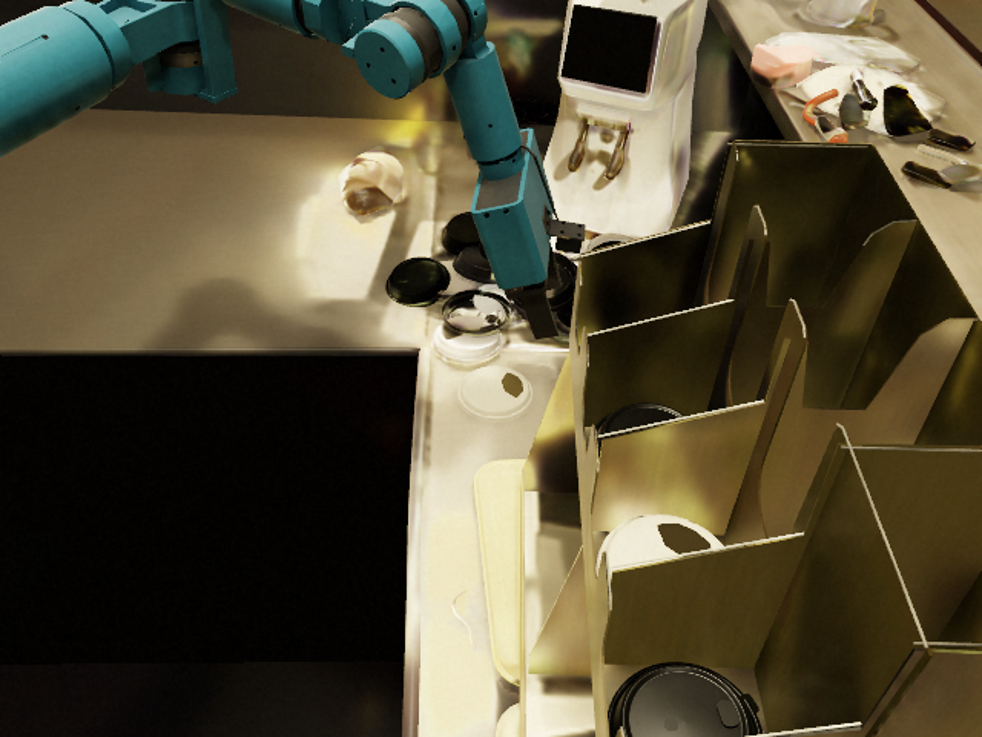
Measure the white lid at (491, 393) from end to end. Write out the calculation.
Real size ≈ 9.0 cm
Opposite edges: (457, 393), (533, 393)
Size in pixels = 533 - 457 = 76 px
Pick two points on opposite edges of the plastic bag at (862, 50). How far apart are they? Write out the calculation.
Real size ≈ 18.1 cm
Opposite edges: (767, 38), (920, 58)
Size in pixels = √((920 - 767)² + (58 - 38)²) = 154 px
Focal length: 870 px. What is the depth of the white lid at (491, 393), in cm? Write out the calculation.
Distance from the camera = focal length × real size / size in pixels = 870 × 9.0 / 76 = 103.0 cm
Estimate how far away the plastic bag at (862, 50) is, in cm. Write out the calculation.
Distance from the camera = focal length × real size / size in pixels = 870 × 18.1 / 154 = 102.3 cm
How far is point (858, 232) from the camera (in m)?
0.654
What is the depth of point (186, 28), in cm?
80.6
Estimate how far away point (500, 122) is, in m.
0.739
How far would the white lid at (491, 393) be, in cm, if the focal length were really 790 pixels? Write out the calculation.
Distance from the camera = focal length × real size / size in pixels = 790 × 9.0 / 76 = 93.6 cm
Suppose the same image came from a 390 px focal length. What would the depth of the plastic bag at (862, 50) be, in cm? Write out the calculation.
Distance from the camera = focal length × real size / size in pixels = 390 × 18.1 / 154 = 45.8 cm
